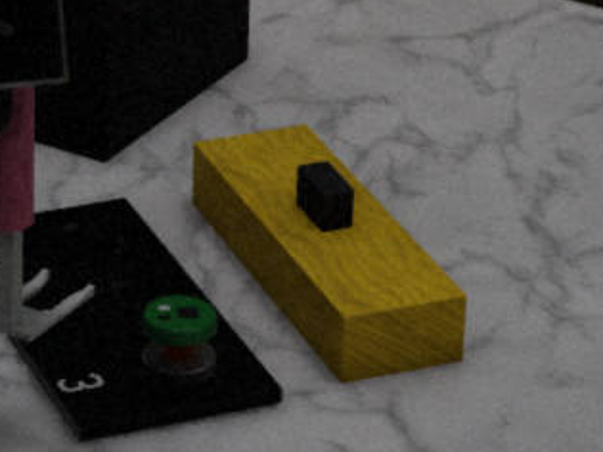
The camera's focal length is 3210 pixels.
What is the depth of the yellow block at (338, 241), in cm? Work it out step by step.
Physical size ≈ 6.7 cm
Edge pixels: (271, 298), (382, 206)
Size in pixels = √((382 - 271)² + (298 - 206)²) = 144 px
Distance = focal length · physical size / size in pixels = 3210 · 6.7 / 144 = 149.4 cm
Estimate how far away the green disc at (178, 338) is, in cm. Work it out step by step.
Physical size ≈ 4.0 cm
Edge pixels: (178, 294), (178, 386)
Size in pixels = 386 - 294 = 92 px
Distance = focal length · physical size / size in pixels = 3210 · 4.0 / 92 = 139.6 cm
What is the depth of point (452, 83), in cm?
164.9
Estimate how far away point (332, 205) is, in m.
1.430
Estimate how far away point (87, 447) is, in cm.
133.7
